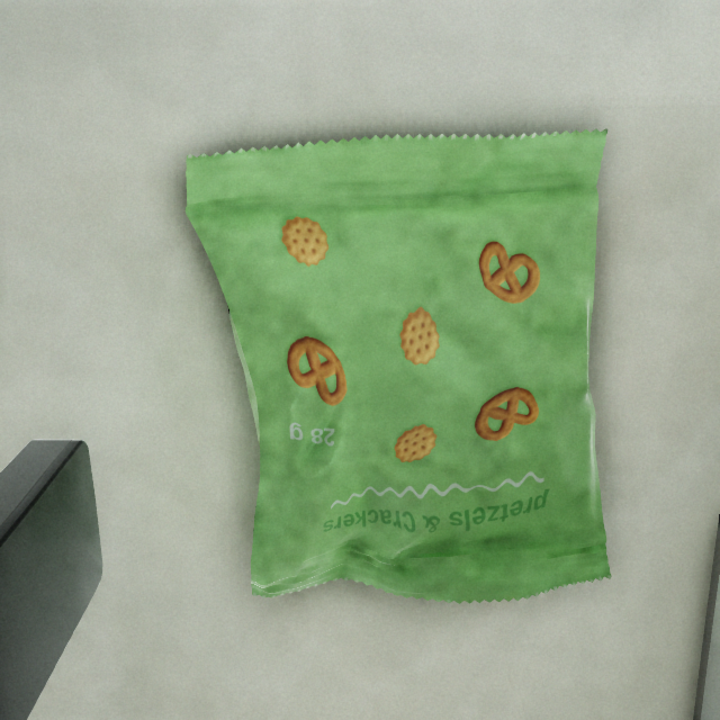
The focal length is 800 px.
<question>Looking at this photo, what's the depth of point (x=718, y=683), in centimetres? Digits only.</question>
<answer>22.6</answer>
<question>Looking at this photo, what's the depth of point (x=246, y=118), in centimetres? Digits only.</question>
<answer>15.8</answer>
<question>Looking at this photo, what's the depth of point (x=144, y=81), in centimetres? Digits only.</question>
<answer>15.1</answer>
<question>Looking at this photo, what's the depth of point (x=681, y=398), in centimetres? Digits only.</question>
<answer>20.4</answer>
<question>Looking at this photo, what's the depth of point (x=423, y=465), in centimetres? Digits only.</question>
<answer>15.8</answer>
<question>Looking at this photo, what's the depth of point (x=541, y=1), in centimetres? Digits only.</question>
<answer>16.5</answer>
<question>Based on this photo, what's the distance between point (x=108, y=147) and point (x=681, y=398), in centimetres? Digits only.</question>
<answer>14.9</answer>
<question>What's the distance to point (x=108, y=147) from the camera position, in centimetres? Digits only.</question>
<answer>15.4</answer>
